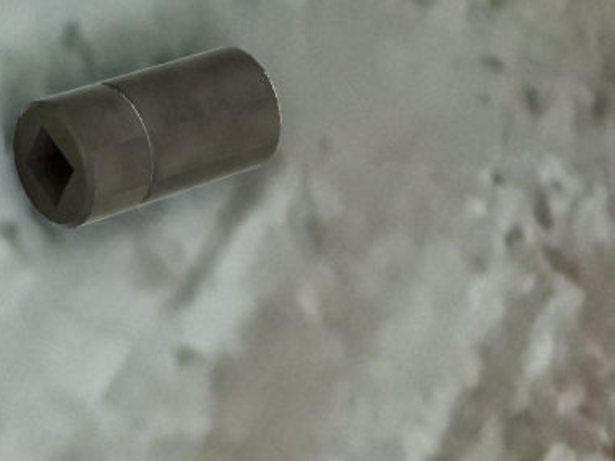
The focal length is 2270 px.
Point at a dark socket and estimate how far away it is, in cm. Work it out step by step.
Pixel: (140, 149)
Edges: (19, 176), (275, 91)
Apparent span = √((275 − 19)² + (176 − 91)²) = 270 px
Actual span ≈ 4.7 cm
Distance = focal length × actual span / apparent span = 2270 × 4.7 / 270 = 39.5 cm
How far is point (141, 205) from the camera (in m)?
0.386
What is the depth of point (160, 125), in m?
0.379
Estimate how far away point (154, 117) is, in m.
0.378
